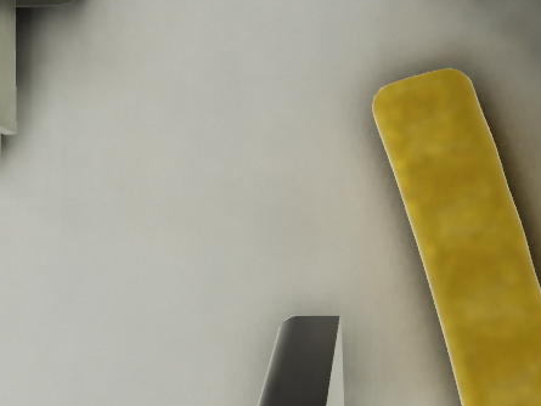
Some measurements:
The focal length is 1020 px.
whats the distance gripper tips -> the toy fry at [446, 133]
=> approximately 30 mm
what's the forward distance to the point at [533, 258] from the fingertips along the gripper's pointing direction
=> approximately 19 mm
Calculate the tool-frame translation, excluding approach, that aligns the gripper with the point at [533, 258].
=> right 5 mm, up 9 mm
